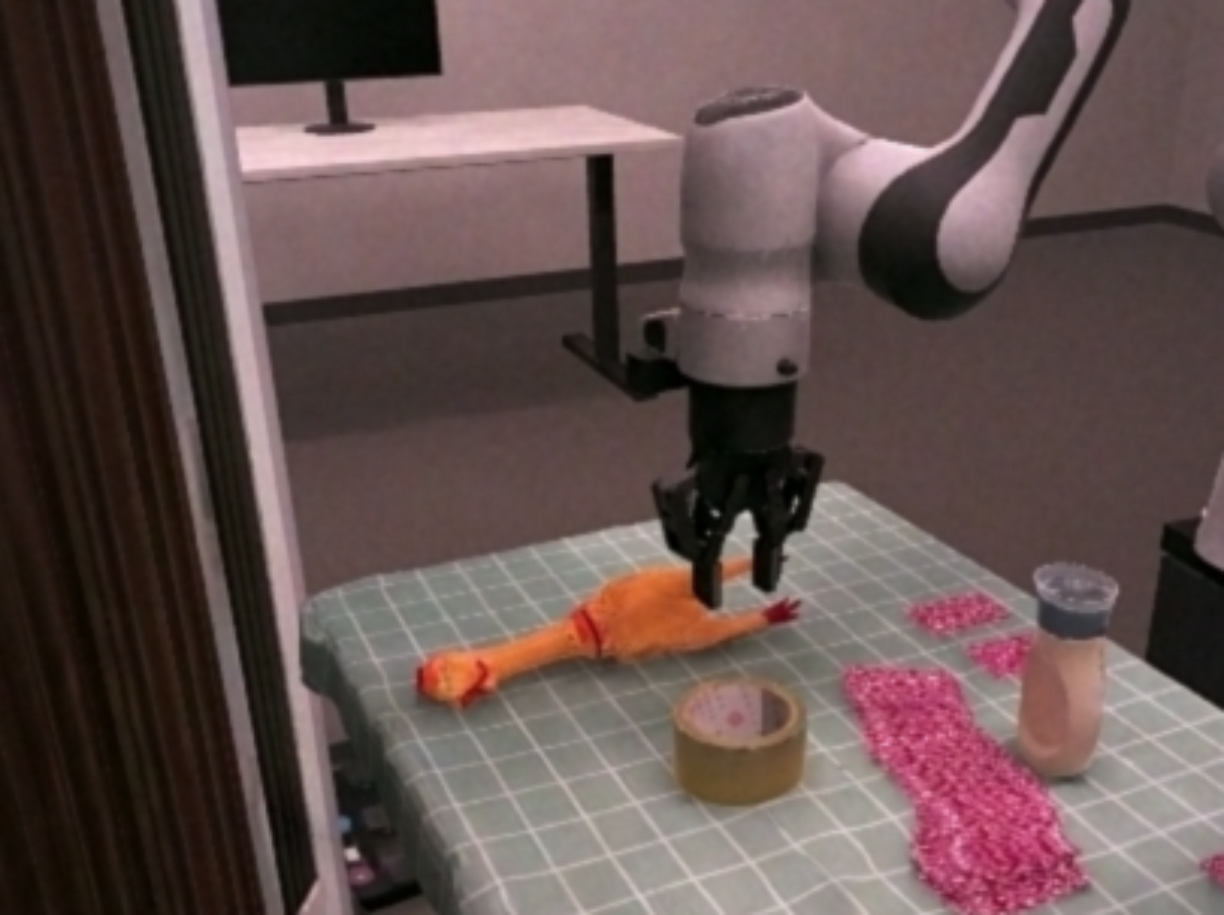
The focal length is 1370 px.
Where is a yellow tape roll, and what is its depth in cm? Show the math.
Pixel: (732, 717)
Opposite edges: (674, 742), (806, 742)
Apparent span = 806 - 674 = 132 px
Real span: about 9.4 cm
Distance = focal length * real span / apparent span = 1370 * 9.4 / 132 = 97.6 cm
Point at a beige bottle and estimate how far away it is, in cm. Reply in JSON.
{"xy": [1050, 699], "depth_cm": 98.2}
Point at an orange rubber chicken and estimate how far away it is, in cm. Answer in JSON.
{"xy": [612, 620], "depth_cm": 113.5}
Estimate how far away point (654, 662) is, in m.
1.161
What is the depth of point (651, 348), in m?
0.965
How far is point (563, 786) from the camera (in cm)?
99.7
